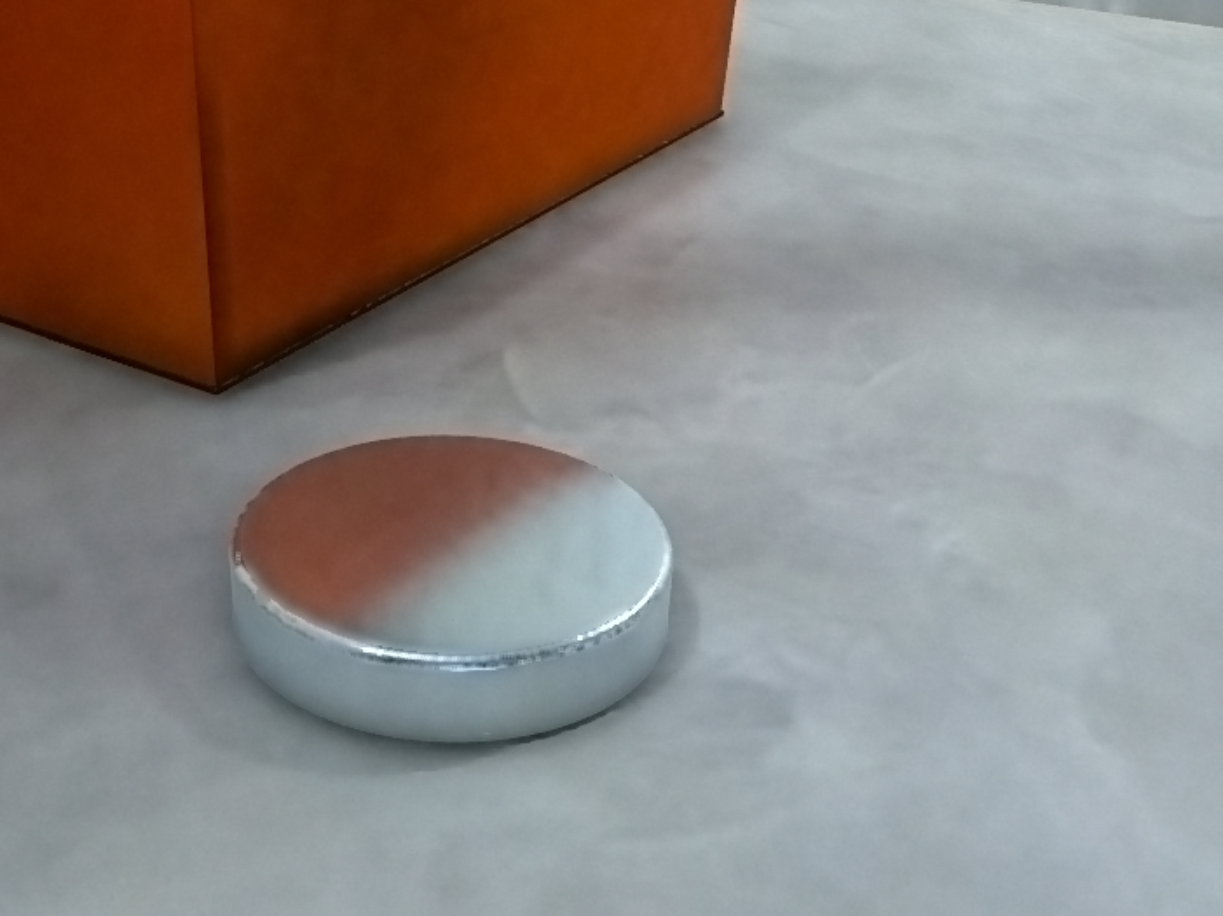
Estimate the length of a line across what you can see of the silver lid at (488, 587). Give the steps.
True span ~ 6.0 cm
Edge pixels: (232, 587), (671, 587)
Apparent span = 671 - 232 = 439 px
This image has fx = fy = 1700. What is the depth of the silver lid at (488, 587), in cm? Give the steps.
Depth = focal length * true span / apparent span = 1700 * 6.0 / 439 = 23.2 cm
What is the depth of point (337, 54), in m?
0.298
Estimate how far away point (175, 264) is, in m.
0.289
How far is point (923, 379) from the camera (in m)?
0.334
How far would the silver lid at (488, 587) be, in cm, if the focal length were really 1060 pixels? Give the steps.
Depth = focal length * true span / apparent span = 1060 * 6.0 / 439 = 14.5 cm
